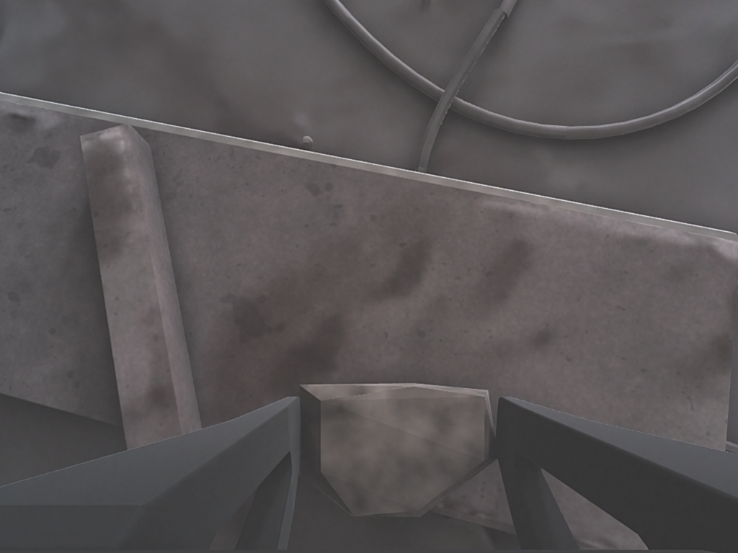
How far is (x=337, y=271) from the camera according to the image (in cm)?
16.1

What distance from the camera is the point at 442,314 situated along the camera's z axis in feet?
0.518

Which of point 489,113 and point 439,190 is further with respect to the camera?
point 489,113

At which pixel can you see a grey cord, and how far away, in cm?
(451, 94), 18.8 cm

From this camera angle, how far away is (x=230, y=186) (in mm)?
168

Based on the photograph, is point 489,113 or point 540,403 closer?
point 540,403

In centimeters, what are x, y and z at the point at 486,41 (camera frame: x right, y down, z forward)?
(4.6, -9.1, 19.1)

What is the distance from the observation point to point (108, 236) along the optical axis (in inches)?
5.84

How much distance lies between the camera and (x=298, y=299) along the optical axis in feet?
0.523

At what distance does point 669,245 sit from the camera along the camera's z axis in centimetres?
16.2

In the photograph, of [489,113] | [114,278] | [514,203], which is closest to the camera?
[114,278]

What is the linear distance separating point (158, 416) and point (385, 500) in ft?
0.225

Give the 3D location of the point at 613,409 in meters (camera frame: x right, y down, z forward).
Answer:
(0.075, 0.041, 0.151)

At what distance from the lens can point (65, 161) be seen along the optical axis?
17.1 centimetres

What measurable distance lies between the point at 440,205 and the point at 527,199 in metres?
0.030

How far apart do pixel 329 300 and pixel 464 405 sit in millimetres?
61

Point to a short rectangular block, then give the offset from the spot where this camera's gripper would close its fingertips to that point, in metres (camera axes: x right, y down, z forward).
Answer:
(132, 238), offset (-0.078, -0.047, 0.028)

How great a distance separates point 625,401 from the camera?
0.151 metres

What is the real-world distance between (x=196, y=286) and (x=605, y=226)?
5.38 inches
